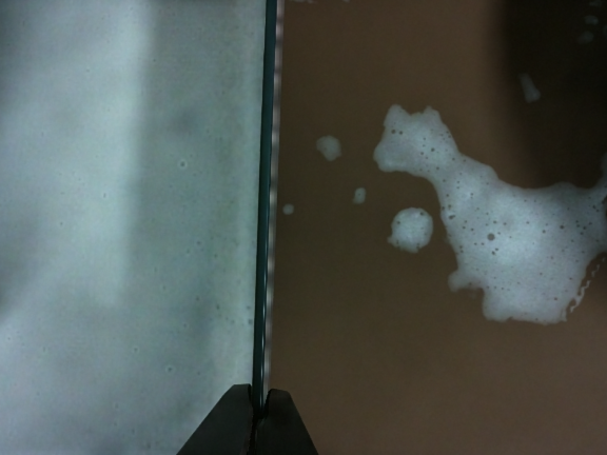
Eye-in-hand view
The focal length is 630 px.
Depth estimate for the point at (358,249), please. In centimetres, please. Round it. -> approximately 18 centimetres
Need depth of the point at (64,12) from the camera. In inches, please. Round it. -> approximately 5 inches
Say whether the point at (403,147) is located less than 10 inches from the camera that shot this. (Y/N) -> Y
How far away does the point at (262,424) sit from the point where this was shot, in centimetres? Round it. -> approximately 8 centimetres
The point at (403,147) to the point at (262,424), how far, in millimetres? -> approximately 113 millimetres
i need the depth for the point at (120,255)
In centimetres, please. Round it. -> approximately 13 centimetres
